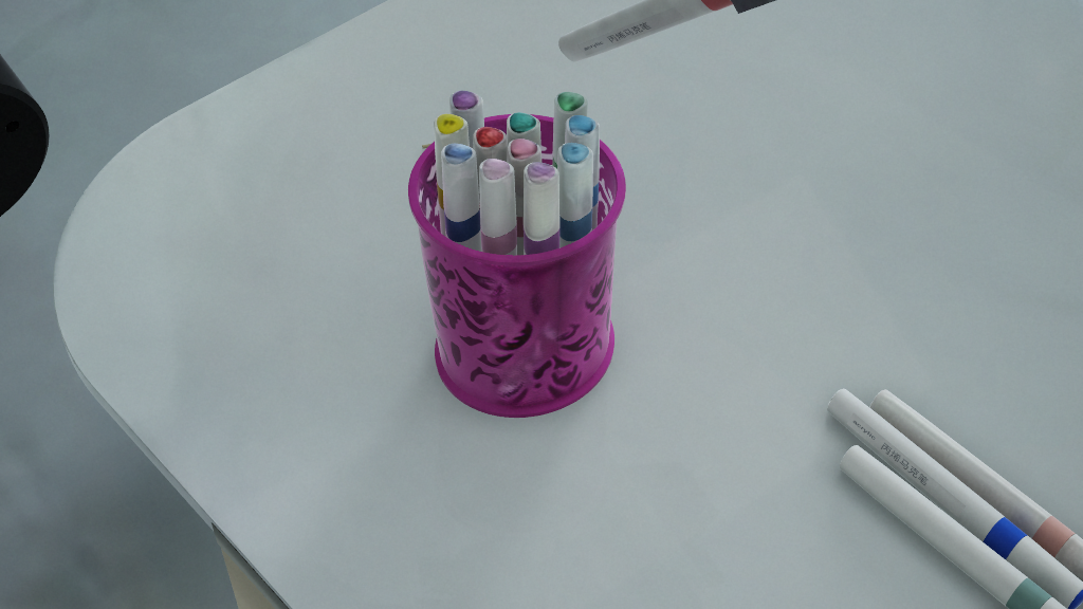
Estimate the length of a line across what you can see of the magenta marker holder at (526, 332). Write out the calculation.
True size ≈ 7.6 cm
Edge pixels: (426, 280), (613, 277)
Size in the image = √((613 - 426)² + (280 - 277)²) = 187 px
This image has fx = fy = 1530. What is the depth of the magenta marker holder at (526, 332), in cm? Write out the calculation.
Distance from the camera = focal length · true size / size in the image = 1530 · 7.6 / 187 = 62.2 cm
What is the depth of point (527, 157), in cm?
56.8
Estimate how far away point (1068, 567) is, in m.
0.592
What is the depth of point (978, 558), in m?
0.588
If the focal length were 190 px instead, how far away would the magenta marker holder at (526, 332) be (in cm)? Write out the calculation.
Distance from the camera = focal length · true size / size in the image = 190 · 7.6 / 187 = 7.7 cm
